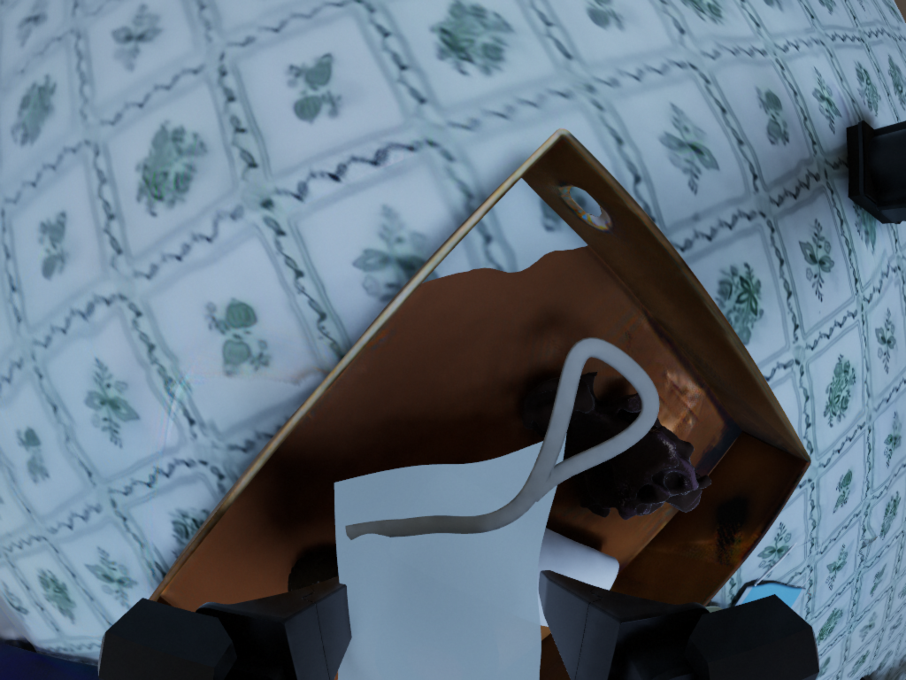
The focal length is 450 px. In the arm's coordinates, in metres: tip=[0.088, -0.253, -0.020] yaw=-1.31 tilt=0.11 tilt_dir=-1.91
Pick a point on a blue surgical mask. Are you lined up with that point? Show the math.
Blue surgical mask: pixel (768, 589)
Going straight down, the gripper lands at: (450, 535)
Gap right in the picture ≈ 0.260 m
Gap up in the picture ≈ -0.115 m
Picture right, in the arm's axes = (cos(yaw), sin(yaw)) = (cos(-1.31), sin(-1.31)) = (0.258, -0.966)
Picture up, in the arm's axes = (-sin(yaw), cos(yaw)) = (0.966, 0.258)
Move = gap right · picture right + gap up · picture up = 0.260 · (0.258, -0.966) + (-0.115) · (0.966, 0.258) = (-0.044, -0.281) m
New position = tip + move = (0.088, -0.253) + (-0.044, -0.281) = (0.044, -0.534) m
Distance to move = √((-0.044)² + (-0.281)²) = 0.284 m
Lined up (within 0.02 m)? 0.284 ≥ 0.02, so no
